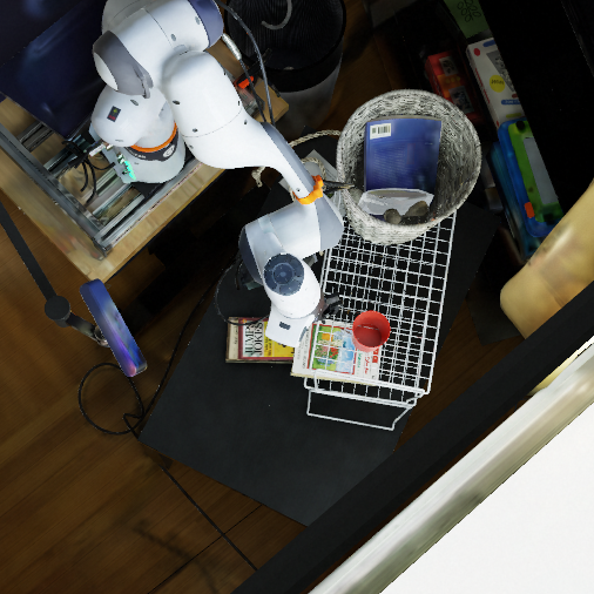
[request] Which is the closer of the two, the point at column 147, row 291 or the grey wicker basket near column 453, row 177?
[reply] Looks like the grey wicker basket near column 453, row 177.
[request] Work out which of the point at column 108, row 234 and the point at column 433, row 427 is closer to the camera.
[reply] The point at column 433, row 427, it seems.
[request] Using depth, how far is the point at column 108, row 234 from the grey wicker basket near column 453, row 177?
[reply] approx 0.75 m
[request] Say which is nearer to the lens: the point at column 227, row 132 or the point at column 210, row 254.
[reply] The point at column 227, row 132 is nearer.
